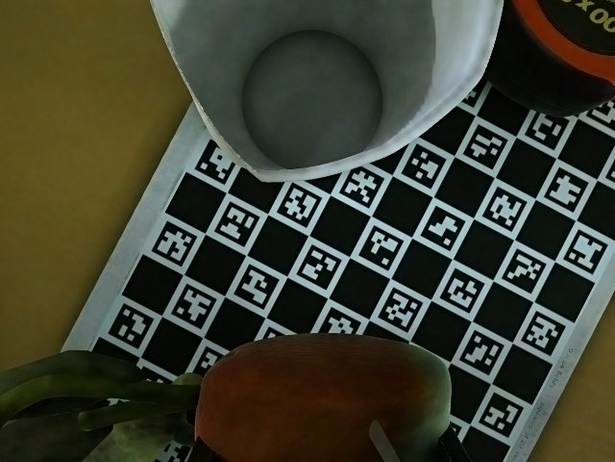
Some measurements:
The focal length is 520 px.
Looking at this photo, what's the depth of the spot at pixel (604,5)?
7.1 inches
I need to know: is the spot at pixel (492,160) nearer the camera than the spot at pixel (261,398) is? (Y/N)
N
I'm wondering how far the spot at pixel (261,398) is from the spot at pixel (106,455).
4.0 inches
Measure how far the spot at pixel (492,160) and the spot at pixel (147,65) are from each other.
6.2 inches
